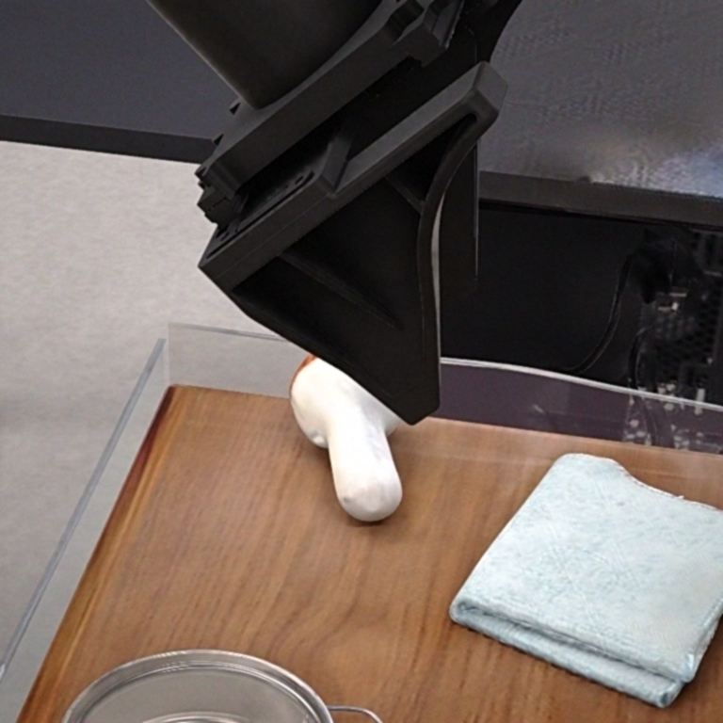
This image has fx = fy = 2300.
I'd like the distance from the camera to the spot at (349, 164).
0.635 metres
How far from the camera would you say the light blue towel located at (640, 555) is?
0.936 metres
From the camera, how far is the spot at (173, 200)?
2.523 metres
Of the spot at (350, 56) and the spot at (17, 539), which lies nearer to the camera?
the spot at (350, 56)
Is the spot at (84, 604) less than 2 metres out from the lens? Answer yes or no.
yes
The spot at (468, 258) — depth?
0.730 metres
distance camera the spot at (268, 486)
0.991 metres
